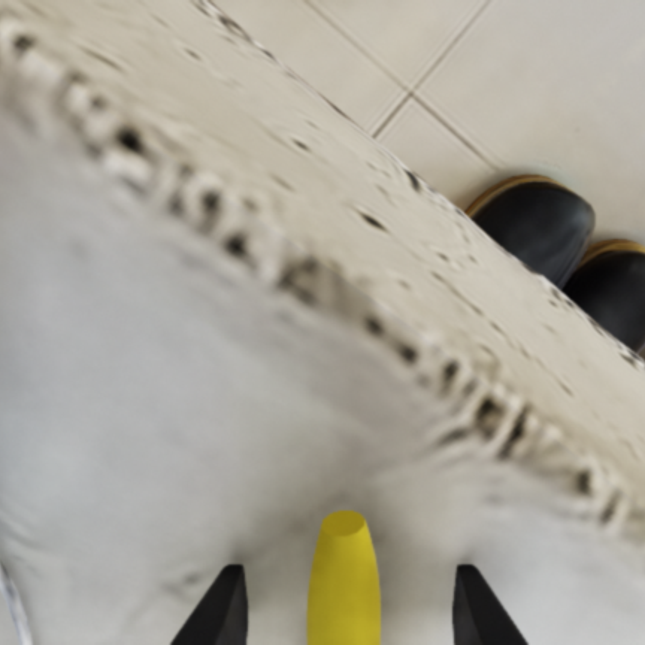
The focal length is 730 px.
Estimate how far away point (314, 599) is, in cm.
11.3
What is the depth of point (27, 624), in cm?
13.3
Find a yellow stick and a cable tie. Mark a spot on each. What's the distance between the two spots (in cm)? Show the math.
Yellow stick: at (339, 574), depth ≈ 10.8 cm
Cable tie: at (15, 608), depth ≈ 12.9 cm
Gap in the image plane ≈ 6.0 cm
Depth gap = 12.9 − 10.8 = 2.1 cm
Distance = √(gap in the image plane² + depth gap²) = √(6.0² + 2.1²) = 6.4 cm
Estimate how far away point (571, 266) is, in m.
0.638
